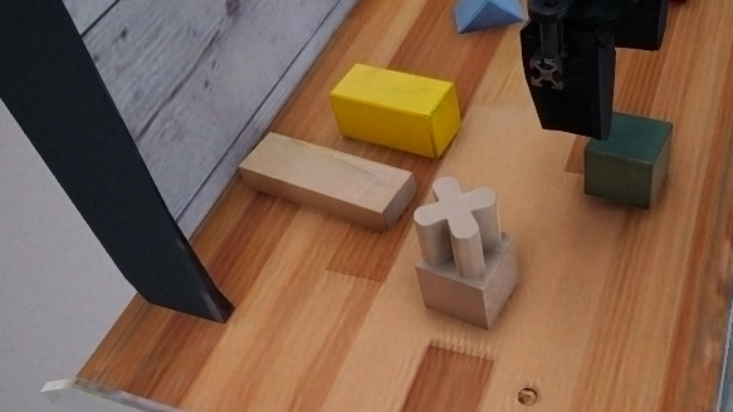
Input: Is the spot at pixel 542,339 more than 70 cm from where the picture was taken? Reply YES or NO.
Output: NO
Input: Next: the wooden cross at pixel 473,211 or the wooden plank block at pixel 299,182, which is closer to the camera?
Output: wooden cross
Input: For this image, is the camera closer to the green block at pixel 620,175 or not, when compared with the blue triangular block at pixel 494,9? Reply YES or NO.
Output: YES
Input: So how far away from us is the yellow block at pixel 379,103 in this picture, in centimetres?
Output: 38.6
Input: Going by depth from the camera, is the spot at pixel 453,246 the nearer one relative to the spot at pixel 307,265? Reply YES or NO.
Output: YES
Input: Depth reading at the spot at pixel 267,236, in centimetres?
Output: 38.0
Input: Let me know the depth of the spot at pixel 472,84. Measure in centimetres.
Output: 42.9
